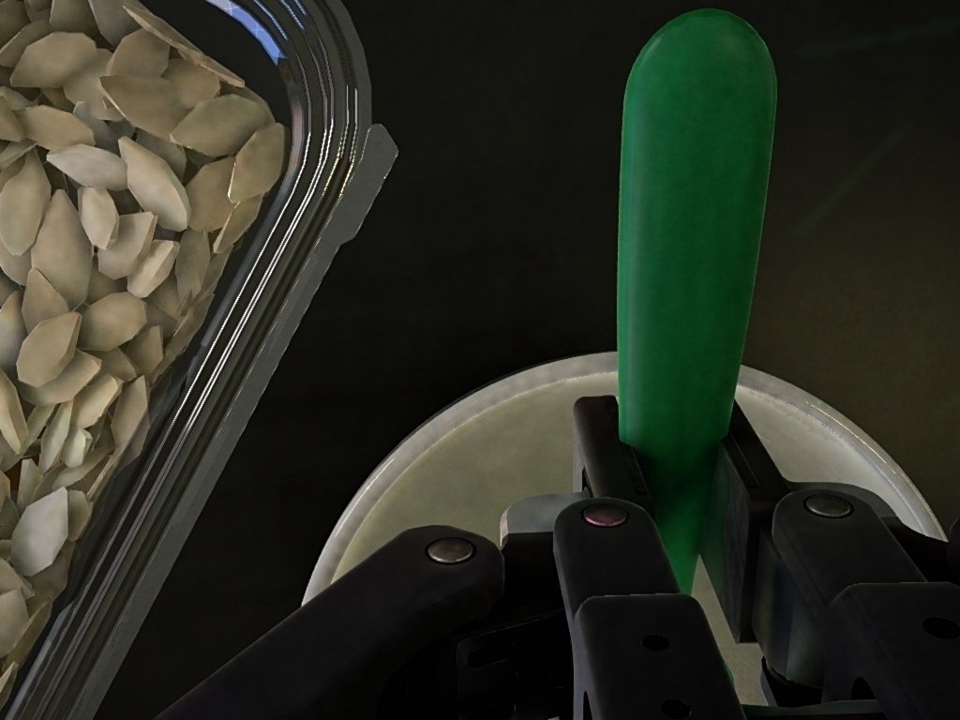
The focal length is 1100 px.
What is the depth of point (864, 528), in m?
0.122
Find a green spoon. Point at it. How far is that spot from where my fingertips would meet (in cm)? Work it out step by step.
Where the fingertips would meet: at (648, 450), depth ~ 17.3 cm
Green spoon: at (703, 103), depth ~ 12.1 cm
Forward = object depth - fingertip depth = 12.1 - 17.3 = -5.2 cm
Right of the fingertips ~ -0.2 cm
Down from the fingertips ~ -4.3 cm
Total distance = sqrt(forward**2 + right**2 + down**2) = sqrt((-5.2)**2 + (-0.2)**2 + (-4.3)**2) = 6.8 cm
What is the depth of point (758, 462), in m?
0.144
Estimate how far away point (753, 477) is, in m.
0.140
